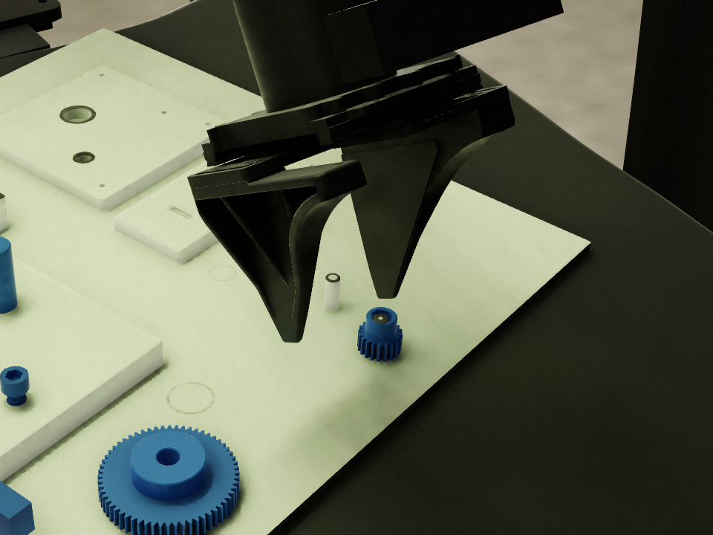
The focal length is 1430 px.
the blue gear wheel located at [169, 464] vs the point at [366, 299], which is further away It would be the point at [366, 299].
Distance between the point at [186, 13] and the blue peg located at [1, 273] please Straight line: 37.6 cm.
Say the depth of the small blue fastener located at [12, 385]. Its depth is about 64.5 cm.
How far is the blue peg located at [1, 273] from me, looking through this camera? The blue peg located at [1, 273] sits about 69.4 cm away.
Tell me the distance from the viewpoint to the point at [545, 281]. Somewhere near 77.6 cm.
